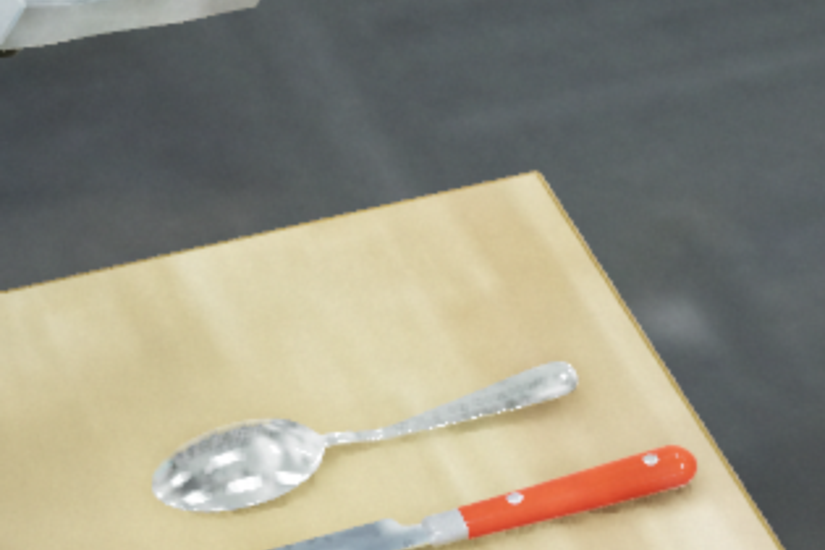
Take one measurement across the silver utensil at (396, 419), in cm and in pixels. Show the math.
True size ≈ 15.6 cm
Edge pixels: (152, 490), (573, 369)
Size in the image = √((573 − 152)² + (490 − 369)²) = 438 px
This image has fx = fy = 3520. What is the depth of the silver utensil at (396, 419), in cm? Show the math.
Distance from the camera = focal length × true size ÷ size in the image = 3520 × 15.6 ÷ 438 = 125.4 cm
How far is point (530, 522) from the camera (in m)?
1.204
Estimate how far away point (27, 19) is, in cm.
99.0
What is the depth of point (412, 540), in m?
1.193
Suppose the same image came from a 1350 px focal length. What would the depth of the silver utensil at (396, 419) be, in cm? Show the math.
Distance from the camera = focal length × true size ÷ size in the image = 1350 × 15.6 ÷ 438 = 48.1 cm
